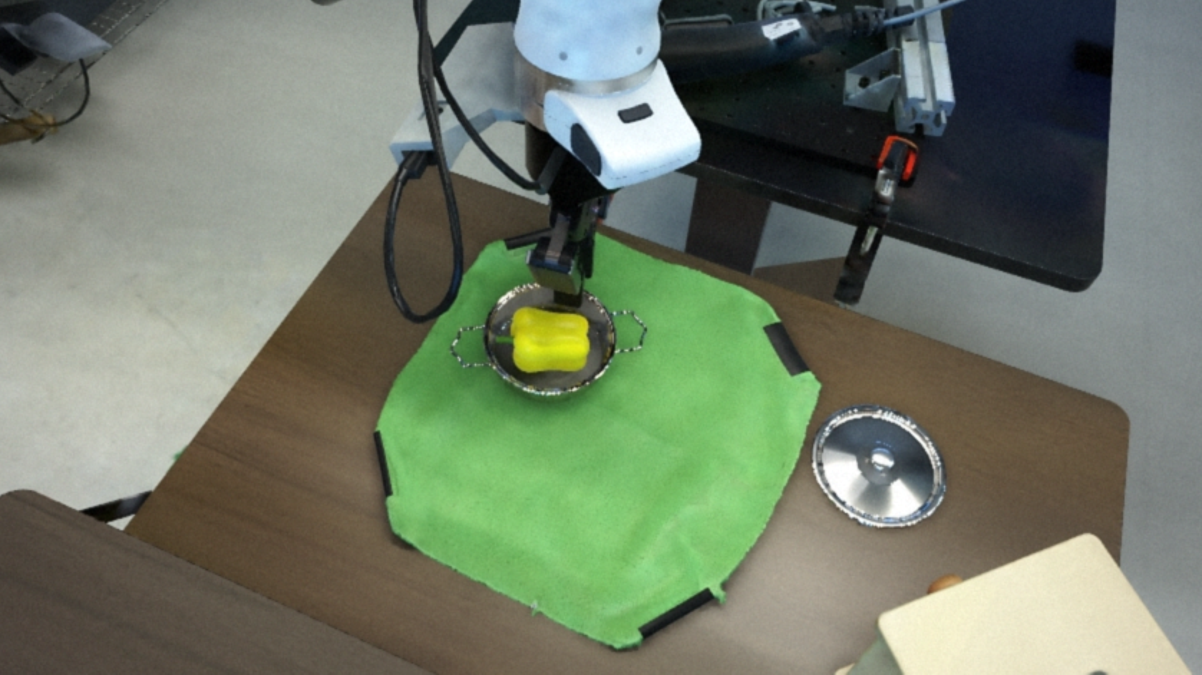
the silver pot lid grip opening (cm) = 9.6
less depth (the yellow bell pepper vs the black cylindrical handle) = yellow bell pepper
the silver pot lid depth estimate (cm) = 69.2
